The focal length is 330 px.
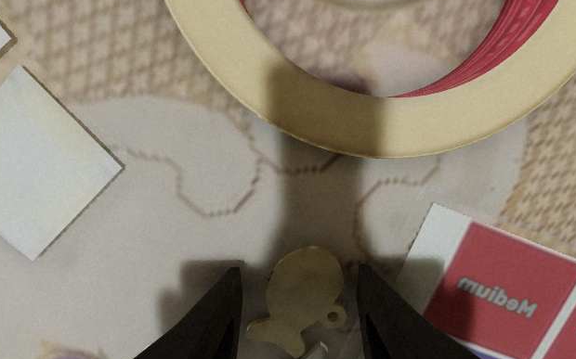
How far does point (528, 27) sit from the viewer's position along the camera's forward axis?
7.2 cm

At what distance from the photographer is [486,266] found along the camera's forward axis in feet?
0.352

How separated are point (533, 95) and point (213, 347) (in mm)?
94

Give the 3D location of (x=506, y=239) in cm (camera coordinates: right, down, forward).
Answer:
(7.3, 2.0, 10.5)

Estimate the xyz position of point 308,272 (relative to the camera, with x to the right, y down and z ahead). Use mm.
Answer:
(7, 30, 109)

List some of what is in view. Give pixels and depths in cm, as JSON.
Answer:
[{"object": "small white square", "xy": [28, 200], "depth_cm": 10.6}, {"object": "pale yellow fish-shaped tag", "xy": [317, 288], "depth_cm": 11.0}]

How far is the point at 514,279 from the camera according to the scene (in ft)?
0.354

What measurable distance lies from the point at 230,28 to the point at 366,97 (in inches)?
1.31

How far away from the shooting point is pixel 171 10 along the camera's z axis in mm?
70

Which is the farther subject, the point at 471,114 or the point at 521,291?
the point at 521,291

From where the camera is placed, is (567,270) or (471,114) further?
(567,270)

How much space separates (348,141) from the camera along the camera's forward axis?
75 millimetres

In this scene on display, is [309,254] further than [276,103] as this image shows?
Yes

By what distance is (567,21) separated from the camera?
6.7cm

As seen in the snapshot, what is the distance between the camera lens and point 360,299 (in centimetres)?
10.3

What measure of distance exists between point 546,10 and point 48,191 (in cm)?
14.2

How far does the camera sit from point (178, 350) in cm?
6.5

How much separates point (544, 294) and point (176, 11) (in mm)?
142
